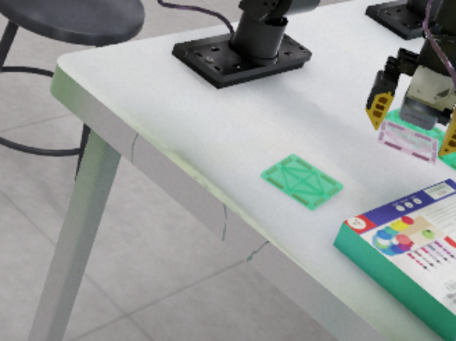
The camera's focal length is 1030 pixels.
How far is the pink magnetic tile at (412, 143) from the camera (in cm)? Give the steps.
Physical size ~ 7.6 cm
Endpoints: (378, 129), (437, 153)
Size in pixels = sqrt((437 - 378)**2 + (153 - 129)**2) = 64 px
Depth = focal length * physical size / size in pixels = 1030 * 7.6 / 64 = 122.3 cm
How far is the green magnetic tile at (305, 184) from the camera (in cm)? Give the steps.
Physical size ~ 7.7 cm
Endpoints: (274, 164), (329, 199)
Size in pixels = sqrt((329 - 274)**2 + (199 - 164)**2) = 65 px
Depth = focal length * physical size / size in pixels = 1030 * 7.7 / 65 = 122.0 cm
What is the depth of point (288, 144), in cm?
125.2
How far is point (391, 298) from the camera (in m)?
1.045
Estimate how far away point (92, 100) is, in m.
1.205
